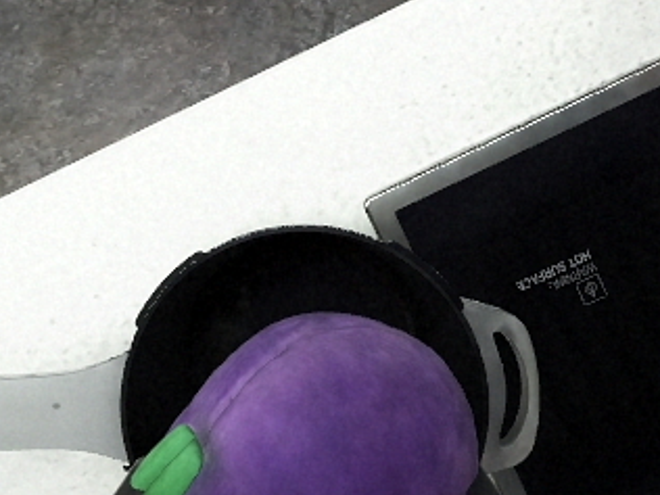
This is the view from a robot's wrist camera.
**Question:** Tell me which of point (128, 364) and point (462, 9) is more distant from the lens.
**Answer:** Point (462, 9).

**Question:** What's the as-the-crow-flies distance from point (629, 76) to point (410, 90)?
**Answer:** 92 millimeters.

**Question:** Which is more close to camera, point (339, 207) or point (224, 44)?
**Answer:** Point (339, 207).

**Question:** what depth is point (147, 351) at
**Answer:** 204 millimeters.

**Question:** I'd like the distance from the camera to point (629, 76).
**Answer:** 265 millimeters.

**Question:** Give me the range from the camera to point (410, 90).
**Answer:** 266 millimeters.

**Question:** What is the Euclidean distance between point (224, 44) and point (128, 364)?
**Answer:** 1022 millimeters.

